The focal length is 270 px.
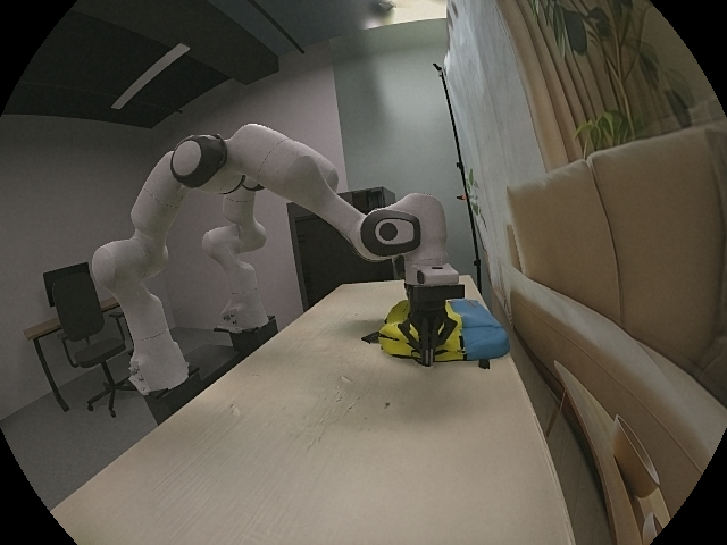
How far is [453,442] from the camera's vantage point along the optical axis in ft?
1.106

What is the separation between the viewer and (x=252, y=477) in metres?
0.296

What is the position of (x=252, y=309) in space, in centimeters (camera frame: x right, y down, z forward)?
(-40.9, 13.6, 94.3)

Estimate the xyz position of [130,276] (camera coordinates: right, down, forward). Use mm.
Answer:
(-528, 9, 456)

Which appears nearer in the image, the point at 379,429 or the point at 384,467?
the point at 384,467

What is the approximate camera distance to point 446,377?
1.688 feet

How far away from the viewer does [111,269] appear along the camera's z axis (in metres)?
0.406

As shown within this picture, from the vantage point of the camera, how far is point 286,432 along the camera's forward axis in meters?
0.403

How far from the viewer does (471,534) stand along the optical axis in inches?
7.12

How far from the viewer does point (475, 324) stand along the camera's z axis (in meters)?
0.600

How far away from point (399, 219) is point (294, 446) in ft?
1.395

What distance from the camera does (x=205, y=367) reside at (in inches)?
32.81

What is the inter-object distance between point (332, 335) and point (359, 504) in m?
0.582

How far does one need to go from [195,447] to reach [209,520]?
0.168 meters

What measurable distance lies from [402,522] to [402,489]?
52mm

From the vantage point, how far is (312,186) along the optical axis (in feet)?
1.677

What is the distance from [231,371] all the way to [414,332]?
0.481m

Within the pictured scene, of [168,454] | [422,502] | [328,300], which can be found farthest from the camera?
[328,300]

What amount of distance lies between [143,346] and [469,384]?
752 mm

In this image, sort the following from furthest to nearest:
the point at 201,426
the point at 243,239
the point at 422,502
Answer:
the point at 243,239
the point at 201,426
the point at 422,502

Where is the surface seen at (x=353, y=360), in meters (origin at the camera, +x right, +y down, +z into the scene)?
(-0.024, 0.217, 0.646)

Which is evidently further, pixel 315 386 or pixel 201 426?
pixel 315 386

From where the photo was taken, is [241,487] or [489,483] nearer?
[489,483]
